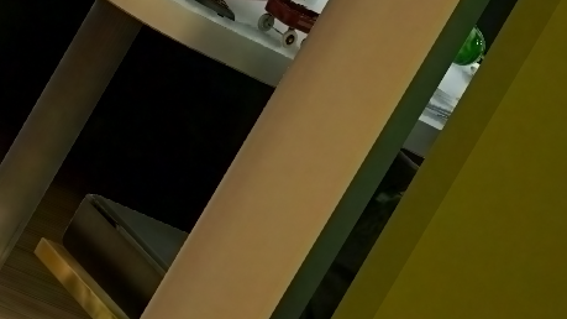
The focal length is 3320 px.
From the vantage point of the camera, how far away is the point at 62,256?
3.429 metres

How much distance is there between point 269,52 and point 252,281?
0.711 metres

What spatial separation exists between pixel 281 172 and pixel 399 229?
135 millimetres

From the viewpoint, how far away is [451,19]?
114.76 inches

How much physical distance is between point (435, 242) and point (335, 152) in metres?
0.121

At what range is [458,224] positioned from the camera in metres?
2.766

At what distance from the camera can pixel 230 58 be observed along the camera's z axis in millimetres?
3497

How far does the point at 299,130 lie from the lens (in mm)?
2861

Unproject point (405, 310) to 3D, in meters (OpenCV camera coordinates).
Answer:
(0.102, 0.126, 2.778)

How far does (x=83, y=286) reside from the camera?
337.0cm

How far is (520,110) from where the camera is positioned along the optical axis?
2.749m

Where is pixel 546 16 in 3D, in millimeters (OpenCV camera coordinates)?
(216, -117, 2730)

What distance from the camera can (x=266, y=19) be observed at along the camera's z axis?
3608 millimetres

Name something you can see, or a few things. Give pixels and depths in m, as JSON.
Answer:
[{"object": "red toy cart", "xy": [292, 12], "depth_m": 3.569}]
